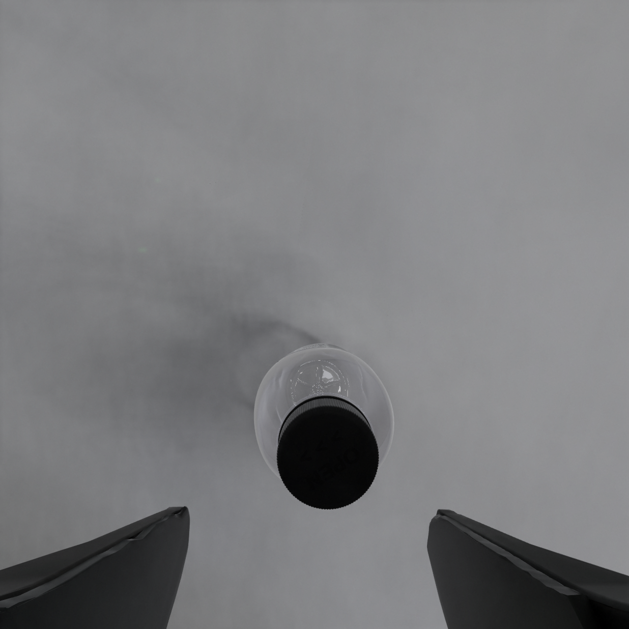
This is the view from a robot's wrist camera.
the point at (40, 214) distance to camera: 28.4 cm
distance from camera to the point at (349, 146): 28.8 cm
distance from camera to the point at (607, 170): 28.9 cm
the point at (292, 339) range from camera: 28.2 cm
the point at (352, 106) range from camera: 28.9 cm
